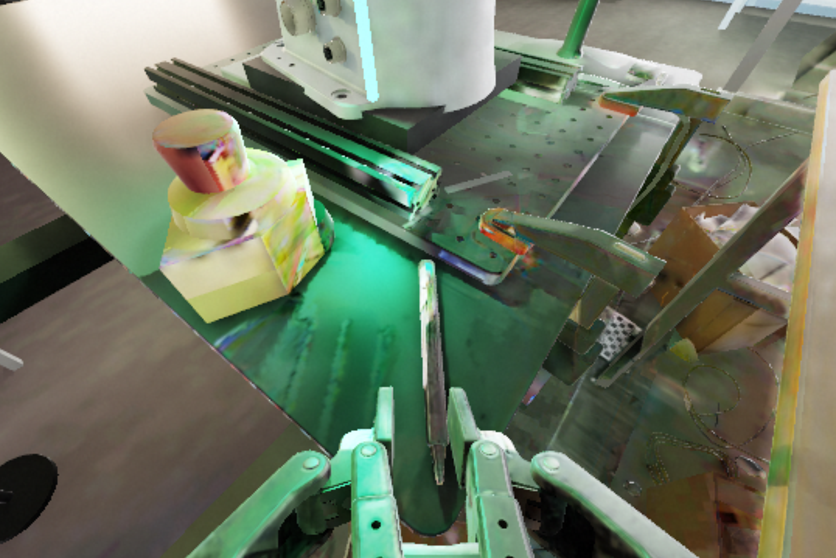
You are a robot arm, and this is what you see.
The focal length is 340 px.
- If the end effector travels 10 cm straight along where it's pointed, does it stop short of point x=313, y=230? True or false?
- false
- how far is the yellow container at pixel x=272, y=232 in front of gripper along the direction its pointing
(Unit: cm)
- about 5.3 cm
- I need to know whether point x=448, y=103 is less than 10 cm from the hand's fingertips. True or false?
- false
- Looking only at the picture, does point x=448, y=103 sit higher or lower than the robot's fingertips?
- higher
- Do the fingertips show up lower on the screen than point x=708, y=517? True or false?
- false
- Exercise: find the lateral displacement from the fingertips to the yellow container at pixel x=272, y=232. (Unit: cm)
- left: 8.0 cm
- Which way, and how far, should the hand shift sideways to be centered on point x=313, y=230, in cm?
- left: 6.6 cm
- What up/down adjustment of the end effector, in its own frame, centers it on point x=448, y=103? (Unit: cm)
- up: 16.1 cm
